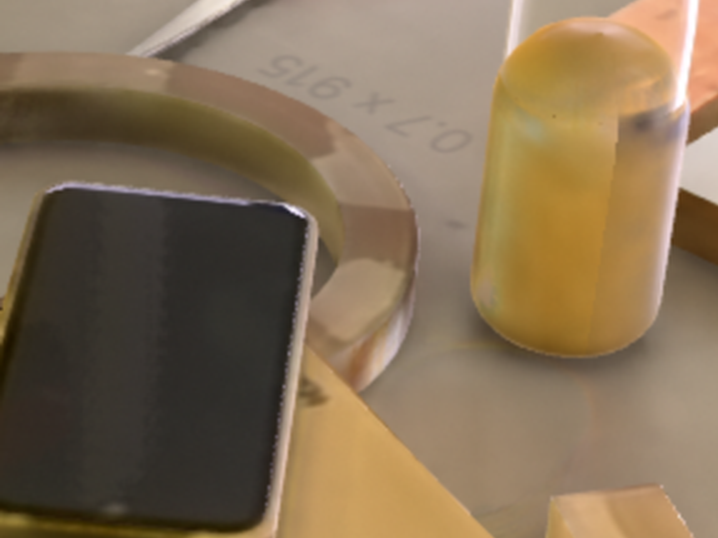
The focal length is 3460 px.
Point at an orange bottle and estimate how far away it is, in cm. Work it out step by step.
Pixel: (576, 136)
Endpoints: (498, 72), (690, 96)
Span in the image = √((690 - 498)² + (96 - 72)²) = 193 px
Real span ≈ 5.9 cm
Distance from the camera = focal length × real span / span in the image = 3460 × 5.9 / 193 = 105.8 cm
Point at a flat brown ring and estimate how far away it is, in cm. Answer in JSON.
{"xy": [316, 173], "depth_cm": 111.4}
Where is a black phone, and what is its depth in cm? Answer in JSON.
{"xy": [163, 394], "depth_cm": 89.4}
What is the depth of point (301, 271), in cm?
95.5
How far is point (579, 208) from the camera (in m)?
1.041
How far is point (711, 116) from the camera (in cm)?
120.3
